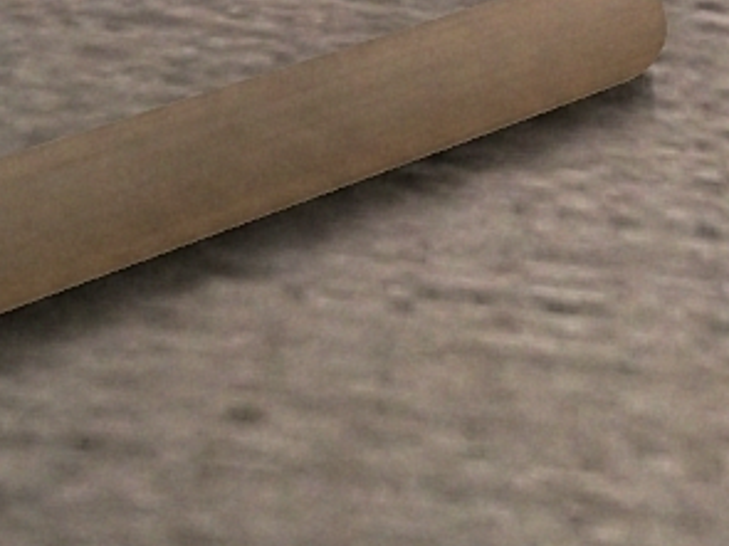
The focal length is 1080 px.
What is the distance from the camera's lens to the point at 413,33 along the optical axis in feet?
0.40

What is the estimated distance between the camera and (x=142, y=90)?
0.450ft

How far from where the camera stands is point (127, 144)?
0.11 meters

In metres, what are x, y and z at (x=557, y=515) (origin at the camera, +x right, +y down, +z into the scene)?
(0.018, 0.023, 0.100)

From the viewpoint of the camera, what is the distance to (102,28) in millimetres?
145

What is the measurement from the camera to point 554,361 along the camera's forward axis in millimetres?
111

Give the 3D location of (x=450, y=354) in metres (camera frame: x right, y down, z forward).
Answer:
(0.009, 0.008, 0.112)

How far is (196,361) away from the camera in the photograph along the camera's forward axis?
11.0 centimetres

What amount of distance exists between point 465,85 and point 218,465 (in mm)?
49

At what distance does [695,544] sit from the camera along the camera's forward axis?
9.8 centimetres

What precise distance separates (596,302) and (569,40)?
0.03 m

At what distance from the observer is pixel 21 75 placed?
138 millimetres

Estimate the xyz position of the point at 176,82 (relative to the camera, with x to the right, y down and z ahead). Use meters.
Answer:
(-0.024, -0.024, 0.138)

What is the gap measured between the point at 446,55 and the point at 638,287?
0.03 metres

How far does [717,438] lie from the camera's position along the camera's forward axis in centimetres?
10.6

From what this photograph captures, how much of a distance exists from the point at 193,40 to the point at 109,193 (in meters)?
0.04

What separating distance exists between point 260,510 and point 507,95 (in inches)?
2.15
